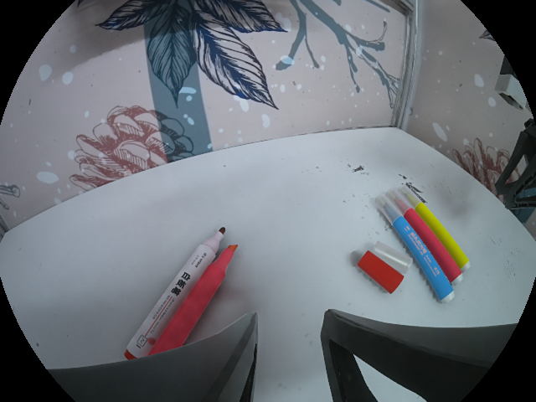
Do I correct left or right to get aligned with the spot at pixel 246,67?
left
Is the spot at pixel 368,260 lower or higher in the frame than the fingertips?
higher
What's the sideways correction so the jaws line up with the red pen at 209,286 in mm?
left: 47 mm
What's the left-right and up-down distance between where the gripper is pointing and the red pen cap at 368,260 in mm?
right: 68 mm and up: 5 mm
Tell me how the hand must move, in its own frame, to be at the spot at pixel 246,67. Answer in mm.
left: 46 mm, up: 291 mm and forward: 215 mm
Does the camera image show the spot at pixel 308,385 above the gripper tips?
no
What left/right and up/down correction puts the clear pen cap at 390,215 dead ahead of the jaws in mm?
right: 117 mm and up: 36 mm
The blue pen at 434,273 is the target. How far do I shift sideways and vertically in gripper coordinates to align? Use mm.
right: 133 mm and down: 11 mm
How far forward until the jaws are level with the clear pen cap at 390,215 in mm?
104 mm
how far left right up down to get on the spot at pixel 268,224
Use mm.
left: 8 mm and up: 30 mm
